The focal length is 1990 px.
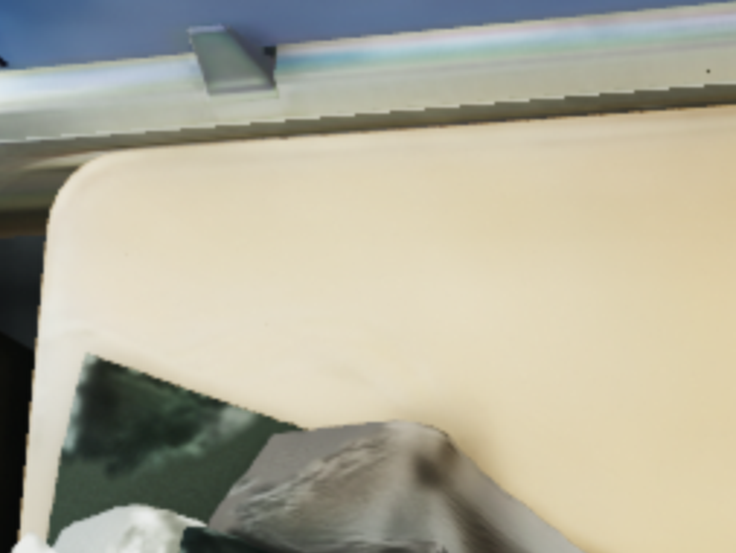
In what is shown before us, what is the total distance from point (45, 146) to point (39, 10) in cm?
18.2

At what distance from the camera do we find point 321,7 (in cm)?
129.5

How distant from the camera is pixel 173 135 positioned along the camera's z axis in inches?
56.81

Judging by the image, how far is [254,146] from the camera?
1.438 meters

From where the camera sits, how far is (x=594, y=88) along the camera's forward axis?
1337mm

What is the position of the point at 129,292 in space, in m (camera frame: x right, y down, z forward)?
(-0.171, 0.012, 1.431)

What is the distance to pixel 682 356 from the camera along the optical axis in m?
1.305

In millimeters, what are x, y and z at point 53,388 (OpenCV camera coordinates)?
(-225, 80, 1425)

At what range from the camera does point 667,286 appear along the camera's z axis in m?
1.322

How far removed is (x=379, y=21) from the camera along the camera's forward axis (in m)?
1.316

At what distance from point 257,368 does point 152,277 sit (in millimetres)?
108

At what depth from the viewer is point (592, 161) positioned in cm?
136.3

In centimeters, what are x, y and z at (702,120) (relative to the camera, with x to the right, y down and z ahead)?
(22.5, -10.4, 135.0)

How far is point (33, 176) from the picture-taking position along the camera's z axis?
1.507m
